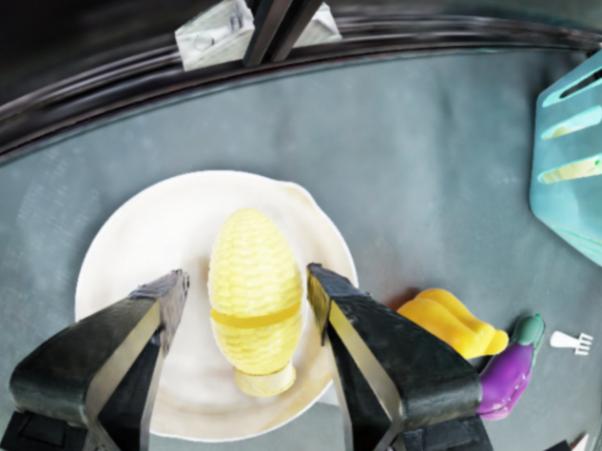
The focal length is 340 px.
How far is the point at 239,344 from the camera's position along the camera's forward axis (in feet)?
0.403

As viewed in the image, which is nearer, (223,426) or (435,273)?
(223,426)

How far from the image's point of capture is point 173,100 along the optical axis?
0.149 m

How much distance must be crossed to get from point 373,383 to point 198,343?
0.103 metres

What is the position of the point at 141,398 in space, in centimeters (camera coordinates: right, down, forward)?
(-4.8, 5.5, 8.9)

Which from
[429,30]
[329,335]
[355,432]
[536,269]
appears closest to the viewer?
[355,432]

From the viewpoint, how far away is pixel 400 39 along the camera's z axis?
0.545 feet

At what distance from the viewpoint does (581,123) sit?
9.52 inches

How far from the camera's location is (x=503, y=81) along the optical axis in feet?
0.722

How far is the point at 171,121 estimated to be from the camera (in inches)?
5.82

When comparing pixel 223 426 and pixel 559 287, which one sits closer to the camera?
pixel 223 426

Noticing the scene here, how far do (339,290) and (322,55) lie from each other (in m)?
0.112

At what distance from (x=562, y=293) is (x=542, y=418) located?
0.456 feet

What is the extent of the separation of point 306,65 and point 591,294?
1.218 feet

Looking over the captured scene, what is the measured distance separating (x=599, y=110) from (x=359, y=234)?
0.269 m

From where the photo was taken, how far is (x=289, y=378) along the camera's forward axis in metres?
0.142

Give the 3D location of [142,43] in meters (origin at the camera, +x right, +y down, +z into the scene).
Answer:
(-0.070, -0.083, 0.128)

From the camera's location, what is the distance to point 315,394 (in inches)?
5.59

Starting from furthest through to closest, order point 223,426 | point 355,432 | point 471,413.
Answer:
point 223,426, point 355,432, point 471,413

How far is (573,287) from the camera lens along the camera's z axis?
0.262 metres

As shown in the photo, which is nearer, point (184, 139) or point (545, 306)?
point (184, 139)

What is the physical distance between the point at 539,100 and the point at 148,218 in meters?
0.295

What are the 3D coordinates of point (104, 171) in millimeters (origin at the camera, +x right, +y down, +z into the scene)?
(-90, -25, 138)
